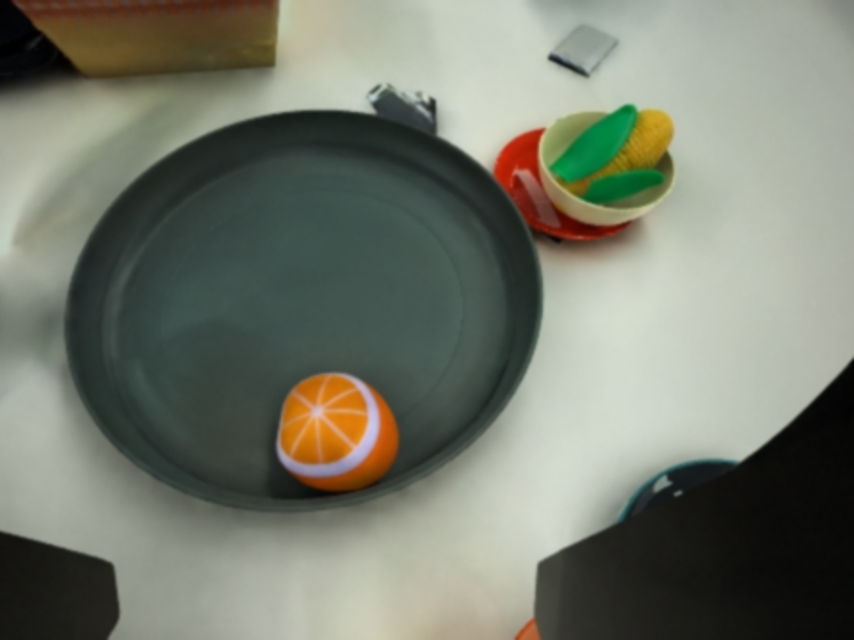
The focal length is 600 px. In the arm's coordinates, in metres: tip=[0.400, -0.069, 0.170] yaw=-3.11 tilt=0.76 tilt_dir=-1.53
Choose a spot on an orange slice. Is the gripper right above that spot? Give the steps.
Orange slice: at (342, 424)
Where the gripper would land: (367, 632)
Gap right in the picture ≈ -0.010 m
Gap up in the picture ≈ 0.079 m
Picture right, in the arm's axes = (cos(yaw), sin(yaw)) = (cos(-3.11), sin(-3.11)) = (-1.000, -0.032)
Picture up, in the arm's axes = (-sin(yaw), cos(yaw)) = (0.032, -1.000)
Move = gap right × picture right + gap up × picture up = -0.010 × (-1.000, -0.032) + 0.079 × (0.032, -1.000) = (0.013, -0.079) m
Goal = tip + move = (0.400, -0.069) + (0.013, -0.079) = (0.413, -0.148) m
Distance to move = √(0.013² + (-0.079)²) = 0.080 m
Lined up (within 0.02 m)? 0.080 ≥ 0.02, so no
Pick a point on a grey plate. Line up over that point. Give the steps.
Grey plate: at (271, 274)
Where the gripper would land: (367, 632)
Gap right in the picture ≈ -0.061 m
Gap up in the picture ≈ 0.188 m
Picture right, in the arm's axes = (cos(yaw), sin(yaw)) = (cos(-3.11), sin(-3.11)) = (-1.000, -0.032)
Picture up, in the arm's axes = (-sin(yaw), cos(yaw)) = (0.032, -1.000)
Move = gap right × picture right + gap up × picture up = -0.061 × (-1.000, -0.032) + 0.188 × (0.032, -1.000) = (0.067, -0.186) m
Goal = tip + move = (0.400, -0.069) + (0.067, -0.186) = (0.467, -0.255) m
Distance to move = √(0.067² + (-0.186)²) = 0.198 m
Already lined up (within 0.02 m)? 0.198 ≥ 0.02, so no
